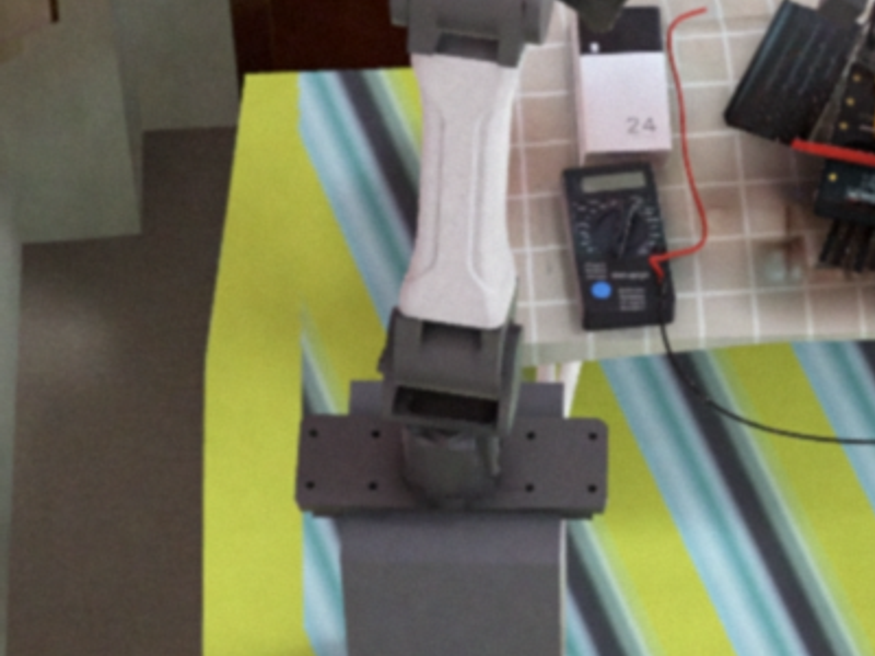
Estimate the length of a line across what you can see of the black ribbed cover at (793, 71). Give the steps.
Actual size ~ 6.4 cm
Opposite edges: (754, 53), (835, 90)
Size in pixels = sqrt((835 - 754)**2 + (90 - 53)**2) = 89 px
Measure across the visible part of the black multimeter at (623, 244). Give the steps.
Actual size ~ 6.7 cm
Opposite edges: (569, 253), (664, 238)
Size in pixels = sqrt((664 - 569)**2 + (253 - 238)**2) = 96 px
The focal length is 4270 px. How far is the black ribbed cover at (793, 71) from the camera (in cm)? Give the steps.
Distance from the camera = focal length * actual size / size in pixels = 4270 * 6.4 / 89 = 307.1 cm
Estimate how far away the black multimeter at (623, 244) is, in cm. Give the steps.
Distance from the camera = focal length * actual size / size in pixels = 4270 * 6.7 / 96 = 298.0 cm
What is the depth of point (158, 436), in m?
3.740
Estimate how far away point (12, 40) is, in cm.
363.6
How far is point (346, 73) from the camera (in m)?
3.345
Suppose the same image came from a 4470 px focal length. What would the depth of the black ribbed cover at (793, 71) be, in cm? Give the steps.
Distance from the camera = focal length * actual size / size in pixels = 4470 * 6.4 / 89 = 321.4 cm
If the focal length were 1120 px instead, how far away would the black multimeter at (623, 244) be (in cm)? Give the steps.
Distance from the camera = focal length * actual size / size in pixels = 1120 * 6.7 / 96 = 78.2 cm
